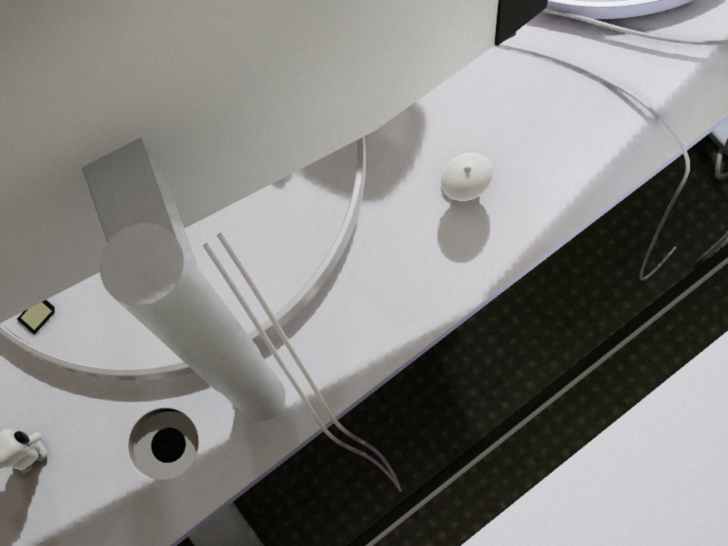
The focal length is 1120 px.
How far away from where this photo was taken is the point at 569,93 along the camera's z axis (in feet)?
3.56

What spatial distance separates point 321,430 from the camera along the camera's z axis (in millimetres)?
1029

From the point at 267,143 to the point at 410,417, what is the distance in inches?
48.31

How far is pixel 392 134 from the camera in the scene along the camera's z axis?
109.0 centimetres

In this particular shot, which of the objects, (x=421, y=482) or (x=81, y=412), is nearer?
(x=81, y=412)

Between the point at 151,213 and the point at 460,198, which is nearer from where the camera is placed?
the point at 151,213

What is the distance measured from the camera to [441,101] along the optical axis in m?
1.09

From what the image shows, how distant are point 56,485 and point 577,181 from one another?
0.56m

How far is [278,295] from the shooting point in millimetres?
1056

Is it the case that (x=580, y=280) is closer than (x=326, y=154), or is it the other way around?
(x=326, y=154)

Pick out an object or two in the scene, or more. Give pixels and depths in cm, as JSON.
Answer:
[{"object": "white figurine", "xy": [473, 182], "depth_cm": 100.7}, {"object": "white charging cable", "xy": [505, 45], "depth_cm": 110.2}, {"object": "desk toy", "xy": [28, 451], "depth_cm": 99.4}]

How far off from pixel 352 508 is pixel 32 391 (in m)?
0.95

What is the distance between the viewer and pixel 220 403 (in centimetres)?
103.3

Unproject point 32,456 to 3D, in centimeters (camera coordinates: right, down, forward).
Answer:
(-29.5, 16.3, 100.2)

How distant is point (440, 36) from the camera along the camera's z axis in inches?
31.15

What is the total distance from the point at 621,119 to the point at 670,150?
55 mm

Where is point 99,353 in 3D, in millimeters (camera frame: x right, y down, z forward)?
(-249, 75, 1056)

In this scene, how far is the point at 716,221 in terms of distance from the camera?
198.8 cm
